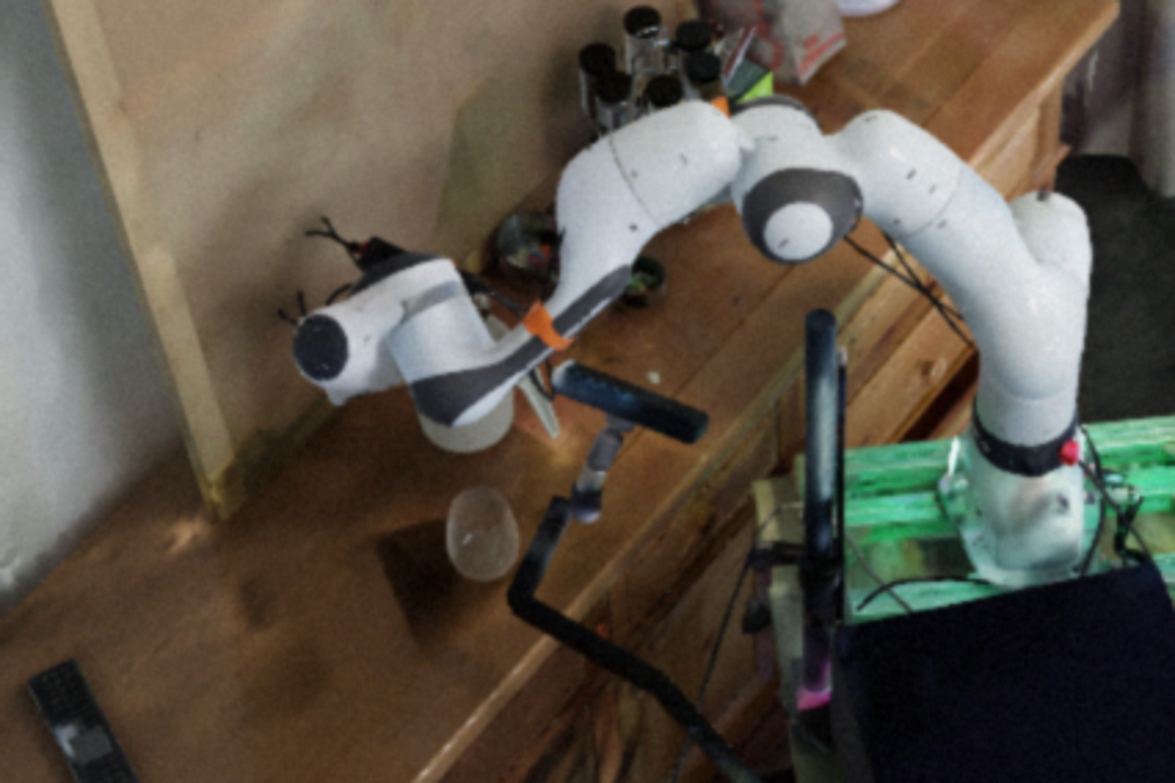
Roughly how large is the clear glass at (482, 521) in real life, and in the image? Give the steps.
Actual size ≈ 10.4 cm
Edge pixels: (482, 485), (482, 581)
Size in the image = 581 - 485 = 96 px
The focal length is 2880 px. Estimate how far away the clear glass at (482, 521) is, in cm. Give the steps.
Distance from the camera = focal length * actual size / size in the image = 2880 * 10.4 / 96 = 312.0 cm
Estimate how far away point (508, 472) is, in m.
3.275
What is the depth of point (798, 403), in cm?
359.1
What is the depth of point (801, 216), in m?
2.855
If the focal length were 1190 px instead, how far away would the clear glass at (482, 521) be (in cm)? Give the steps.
Distance from the camera = focal length * actual size / size in the image = 1190 * 10.4 / 96 = 128.9 cm
